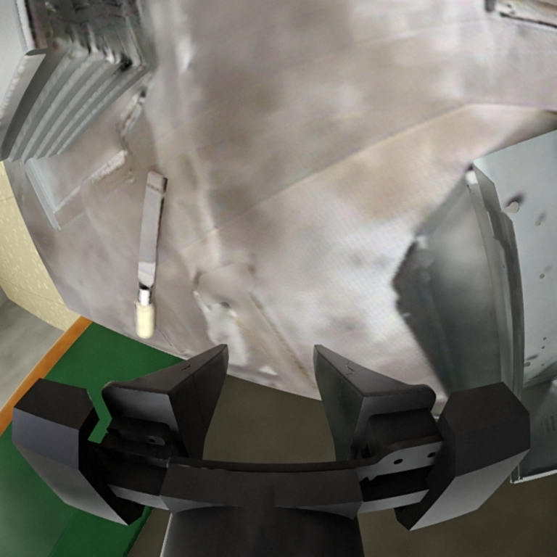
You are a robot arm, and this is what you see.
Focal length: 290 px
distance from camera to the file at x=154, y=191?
The camera is 228 mm from the file at x=154, y=191.
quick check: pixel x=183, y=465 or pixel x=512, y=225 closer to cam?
The closer one is pixel x=183, y=465.
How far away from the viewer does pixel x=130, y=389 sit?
I'd say 84 mm.
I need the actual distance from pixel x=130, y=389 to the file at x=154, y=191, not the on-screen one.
About 193 mm apart.
